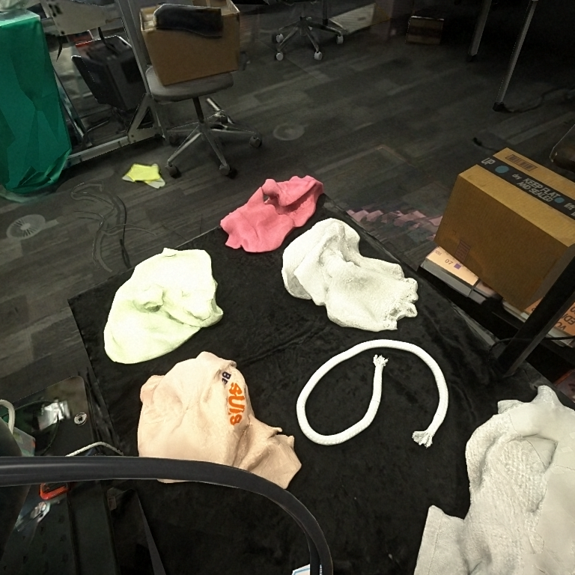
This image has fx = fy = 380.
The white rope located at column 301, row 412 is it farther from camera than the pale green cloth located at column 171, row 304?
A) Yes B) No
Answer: B
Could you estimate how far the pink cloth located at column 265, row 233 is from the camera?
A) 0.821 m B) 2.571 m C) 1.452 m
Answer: A
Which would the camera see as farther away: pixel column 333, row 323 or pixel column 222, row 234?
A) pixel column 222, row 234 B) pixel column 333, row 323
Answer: A
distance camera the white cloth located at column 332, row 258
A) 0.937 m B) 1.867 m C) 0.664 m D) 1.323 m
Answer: C
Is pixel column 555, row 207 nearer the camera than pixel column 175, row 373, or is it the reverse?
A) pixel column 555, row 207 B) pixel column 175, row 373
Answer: B
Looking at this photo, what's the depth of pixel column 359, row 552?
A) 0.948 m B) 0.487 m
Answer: B
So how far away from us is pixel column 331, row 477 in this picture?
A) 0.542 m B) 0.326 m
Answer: A
